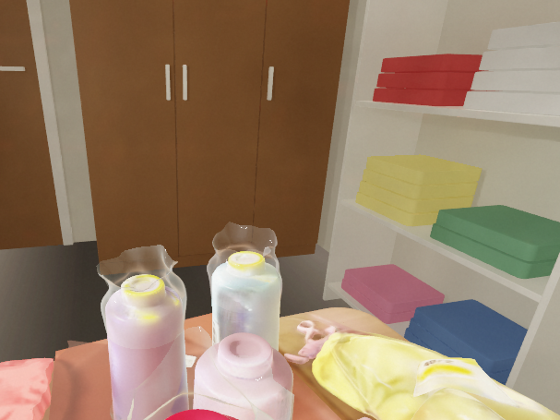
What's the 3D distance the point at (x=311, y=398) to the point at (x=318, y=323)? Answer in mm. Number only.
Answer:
111
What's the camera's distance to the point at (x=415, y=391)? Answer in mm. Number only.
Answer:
247
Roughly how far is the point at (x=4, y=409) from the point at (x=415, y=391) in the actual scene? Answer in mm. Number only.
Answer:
276
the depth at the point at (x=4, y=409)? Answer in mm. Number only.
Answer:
239
